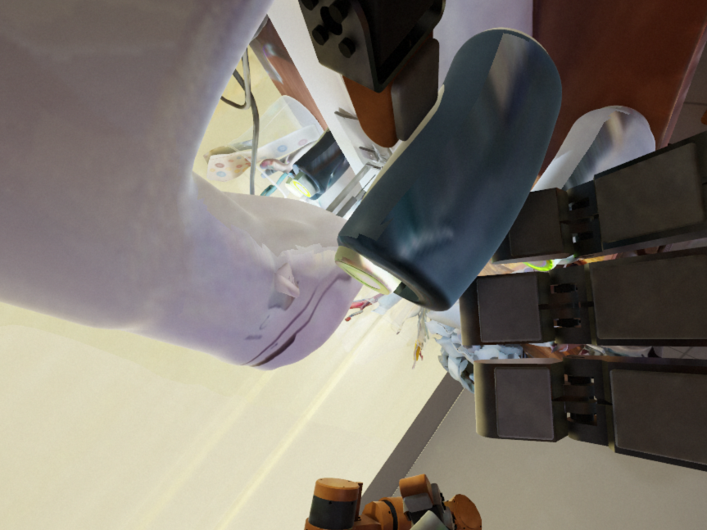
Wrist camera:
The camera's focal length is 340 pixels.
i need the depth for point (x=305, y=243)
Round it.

21 cm.

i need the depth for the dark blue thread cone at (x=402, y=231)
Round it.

11 cm.

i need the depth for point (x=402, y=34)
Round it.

10 cm.

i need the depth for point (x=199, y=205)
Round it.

15 cm.

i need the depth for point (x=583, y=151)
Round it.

20 cm.

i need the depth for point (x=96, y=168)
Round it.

10 cm.

